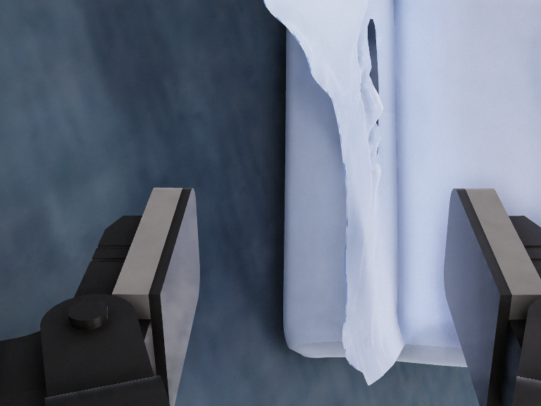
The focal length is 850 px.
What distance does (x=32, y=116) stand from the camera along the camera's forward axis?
0.170 metres

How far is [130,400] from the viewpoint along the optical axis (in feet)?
0.287

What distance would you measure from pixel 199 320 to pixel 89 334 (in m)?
0.097

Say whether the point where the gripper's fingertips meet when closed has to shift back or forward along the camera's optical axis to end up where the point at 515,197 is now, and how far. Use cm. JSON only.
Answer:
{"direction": "forward", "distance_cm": 2.5}

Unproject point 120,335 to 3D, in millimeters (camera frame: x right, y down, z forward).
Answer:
(-19, 16, 106)

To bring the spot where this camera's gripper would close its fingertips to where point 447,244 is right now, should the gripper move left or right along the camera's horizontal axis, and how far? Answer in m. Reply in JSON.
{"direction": "right", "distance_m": 0.023}

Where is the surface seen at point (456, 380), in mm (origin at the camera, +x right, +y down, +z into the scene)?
(66, 63, 299)

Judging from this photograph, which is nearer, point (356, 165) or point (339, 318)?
point (356, 165)

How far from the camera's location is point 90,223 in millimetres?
180

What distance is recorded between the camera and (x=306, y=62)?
21.6cm

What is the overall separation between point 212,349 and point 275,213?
4.1 centimetres

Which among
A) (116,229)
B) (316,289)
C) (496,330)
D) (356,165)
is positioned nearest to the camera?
(496,330)

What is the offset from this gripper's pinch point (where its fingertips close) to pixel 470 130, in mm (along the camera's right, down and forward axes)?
(34, -23, 31)

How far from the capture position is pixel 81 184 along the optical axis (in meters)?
0.179

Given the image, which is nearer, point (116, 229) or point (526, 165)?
point (116, 229)

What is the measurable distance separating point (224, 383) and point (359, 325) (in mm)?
60

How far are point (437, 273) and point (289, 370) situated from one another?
2.44 inches

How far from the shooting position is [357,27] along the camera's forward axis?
0.554 feet

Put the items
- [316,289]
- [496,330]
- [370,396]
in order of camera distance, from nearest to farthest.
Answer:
[496,330] < [316,289] < [370,396]

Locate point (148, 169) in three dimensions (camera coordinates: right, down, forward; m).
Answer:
(-0.027, -0.008, 0.193)

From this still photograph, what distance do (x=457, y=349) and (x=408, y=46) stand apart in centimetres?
6.8

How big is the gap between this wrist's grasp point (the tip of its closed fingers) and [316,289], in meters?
0.060

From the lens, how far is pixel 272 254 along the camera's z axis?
225mm

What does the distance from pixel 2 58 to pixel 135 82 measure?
0.109 ft

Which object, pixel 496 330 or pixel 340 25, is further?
pixel 340 25

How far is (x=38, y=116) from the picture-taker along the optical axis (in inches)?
6.74

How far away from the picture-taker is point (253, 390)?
0.217 m
